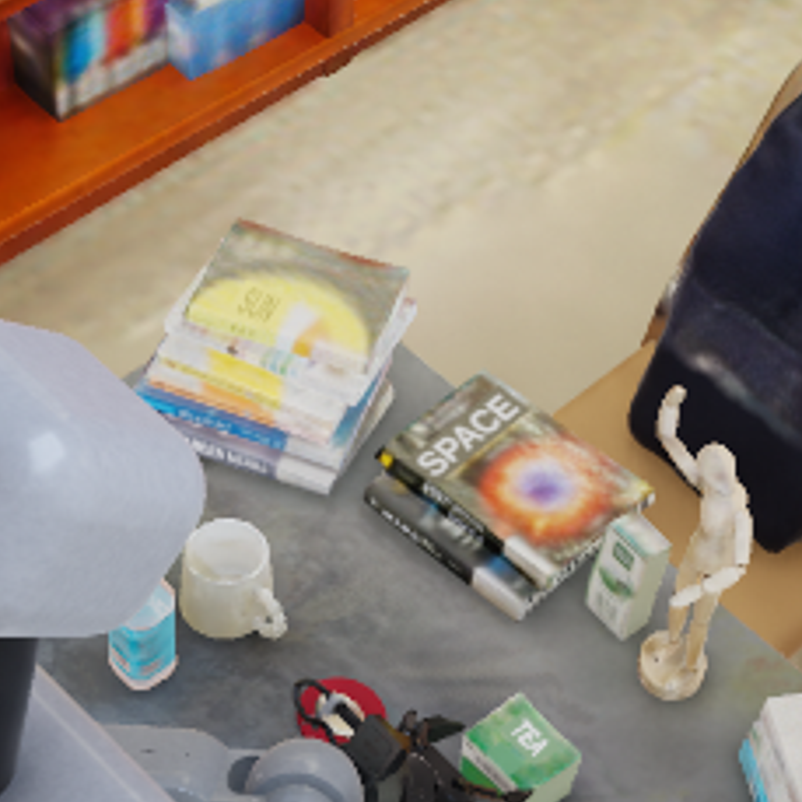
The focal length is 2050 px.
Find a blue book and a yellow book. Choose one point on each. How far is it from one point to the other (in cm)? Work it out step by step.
Blue book: pixel (173, 404), depth ≈ 215.7 cm
Yellow book: pixel (274, 309), depth ≈ 214.8 cm
Gap in the image plane ≈ 14.6 cm
Depth gap = 215.7 - 214.8 = 0.9 cm
Total distance = sqrt(gap in the image plane^2 + depth gap^2) = sqrt(14.6^2 + 0.9^2) = 14.6 cm
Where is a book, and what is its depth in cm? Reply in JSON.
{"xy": [537, 478], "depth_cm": 210.1}
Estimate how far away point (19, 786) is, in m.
1.188
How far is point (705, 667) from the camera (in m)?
2.000
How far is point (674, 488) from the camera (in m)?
2.552
